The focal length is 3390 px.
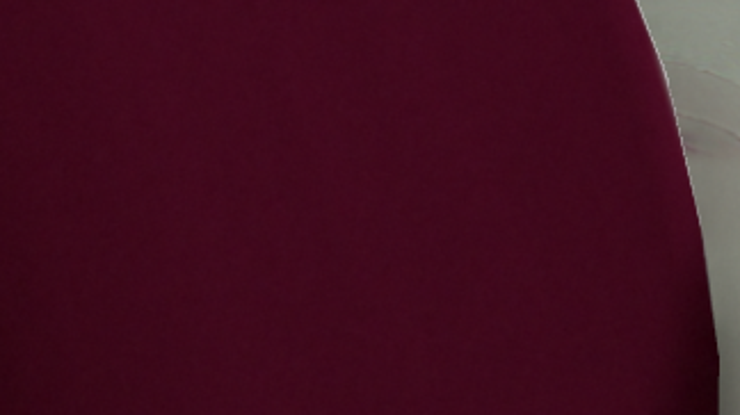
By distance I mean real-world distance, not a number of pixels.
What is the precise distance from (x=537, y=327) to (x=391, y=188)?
2.0cm

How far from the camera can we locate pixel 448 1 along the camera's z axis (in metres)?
0.336

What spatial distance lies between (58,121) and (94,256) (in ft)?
0.044

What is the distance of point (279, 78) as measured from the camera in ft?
1.076

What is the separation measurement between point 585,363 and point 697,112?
67 mm

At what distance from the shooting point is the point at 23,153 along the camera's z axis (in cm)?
32.2

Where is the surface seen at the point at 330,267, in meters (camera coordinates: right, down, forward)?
(-0.004, 0.006, 0.325)

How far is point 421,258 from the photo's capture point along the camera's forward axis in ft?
1.077

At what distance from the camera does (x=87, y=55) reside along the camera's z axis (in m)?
0.324

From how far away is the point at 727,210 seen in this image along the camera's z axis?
1.252 ft

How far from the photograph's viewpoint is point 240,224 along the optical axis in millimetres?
324

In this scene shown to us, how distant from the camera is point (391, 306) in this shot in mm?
326

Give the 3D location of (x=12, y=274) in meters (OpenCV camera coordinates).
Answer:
(-0.034, 0.006, 0.320)

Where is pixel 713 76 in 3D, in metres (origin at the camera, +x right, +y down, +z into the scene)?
(0.040, -0.015, 0.396)

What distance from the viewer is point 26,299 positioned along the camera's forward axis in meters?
0.320
